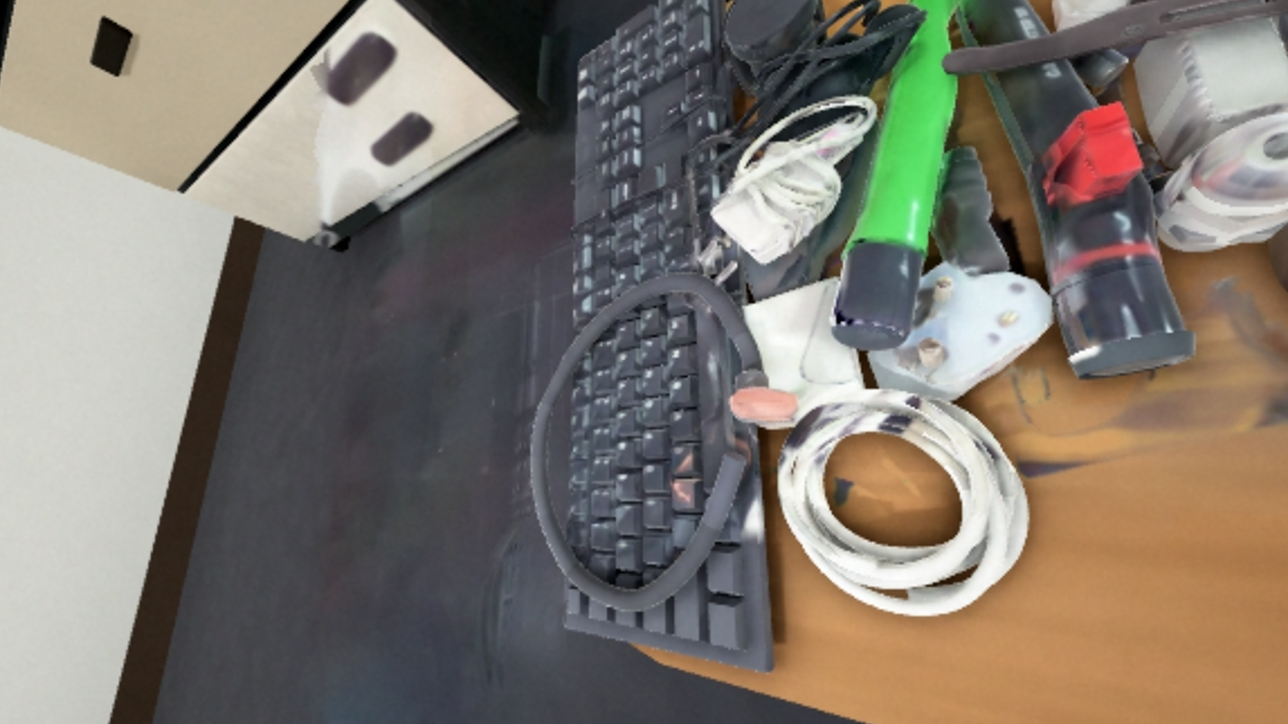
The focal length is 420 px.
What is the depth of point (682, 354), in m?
0.242
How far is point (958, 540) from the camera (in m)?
0.157
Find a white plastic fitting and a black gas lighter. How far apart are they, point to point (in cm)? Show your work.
White plastic fitting: at (1239, 198), depth: about 12.6 cm
Black gas lighter: at (1120, 250), depth: about 14.7 cm
Difference in the image plane: about 1.5 cm
Depth difference = 14.7 - 12.6 = 2.1 cm
Distance = sqrt(difference in the image plane^2 + depth difference^2) = sqrt(1.5^2 + 2.1^2) = 2.6 cm
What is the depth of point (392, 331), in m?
1.013
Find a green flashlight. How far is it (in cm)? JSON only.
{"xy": [906, 163], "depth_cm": 18.3}
